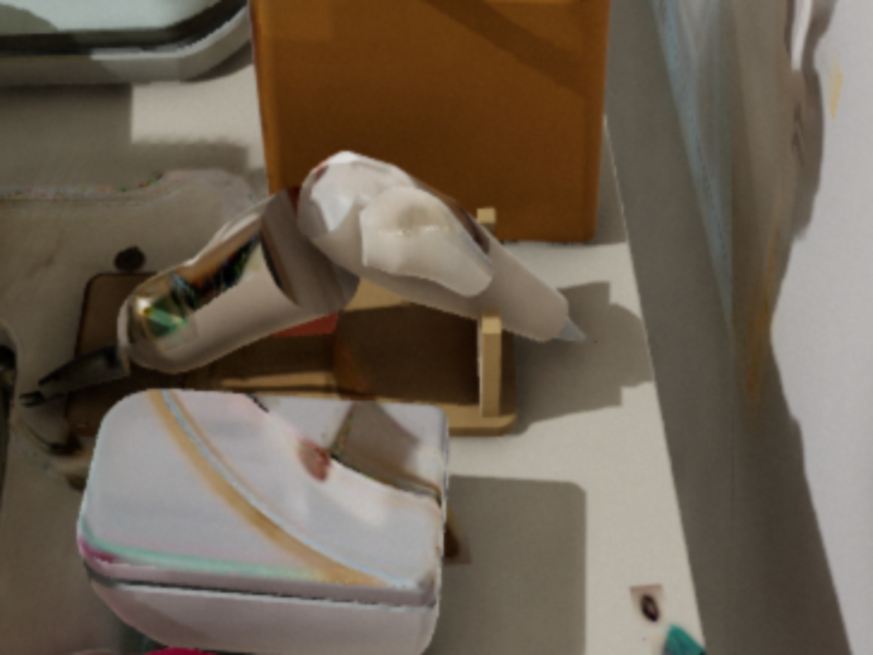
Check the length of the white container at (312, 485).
4.0 in
